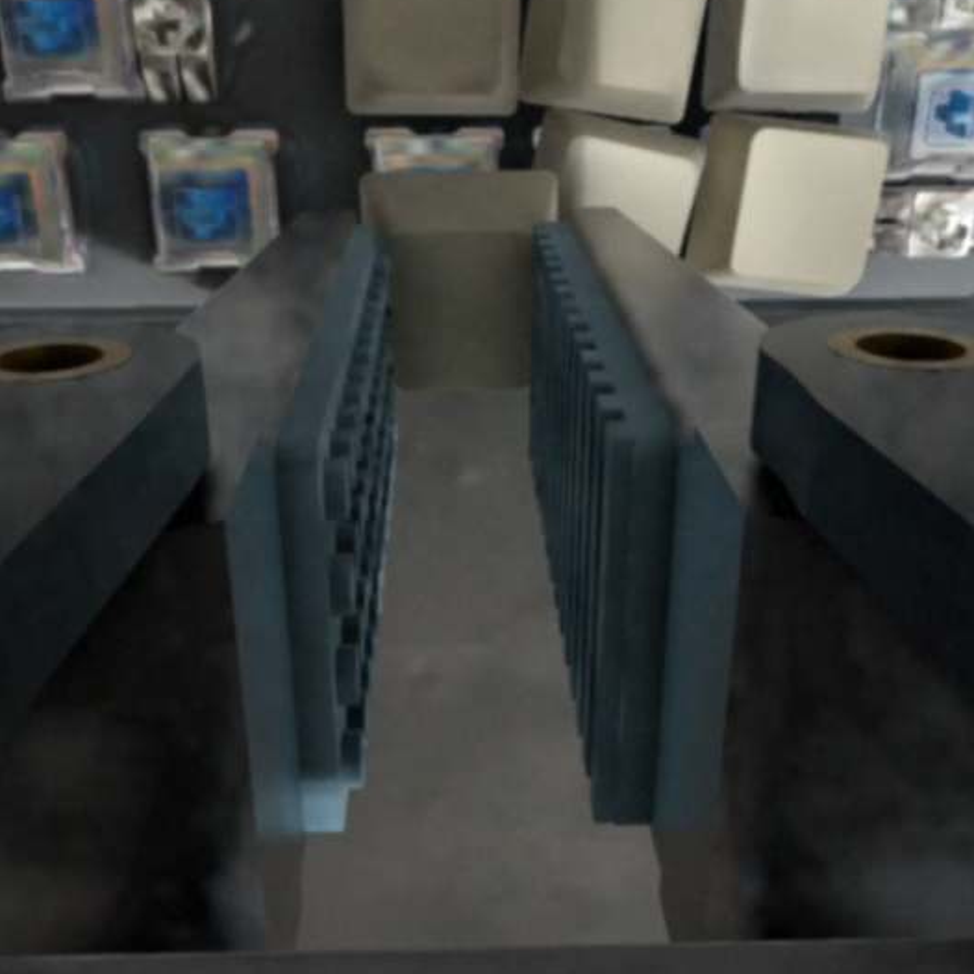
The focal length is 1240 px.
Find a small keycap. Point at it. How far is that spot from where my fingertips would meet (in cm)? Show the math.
Where the fingertips would meet: at (461, 349), depth: about 11.2 cm
Small keycap: at (463, 260), depth: about 10.8 cm
Forward = object depth - fingertip depth = 10.8 - 11.2 = -0.4 cm
Right of the fingertips: about 0.0 cm
Down from the fingertips: about -0.7 cm
Total distance = sqrt(forward^2 + right^2 + down^2) = sqrt((-0.4)^2 + 0.0^2 + (-0.7)^2) = 0.8 cm
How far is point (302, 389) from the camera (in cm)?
6.4
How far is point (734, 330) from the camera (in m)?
0.070
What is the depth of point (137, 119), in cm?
14.2
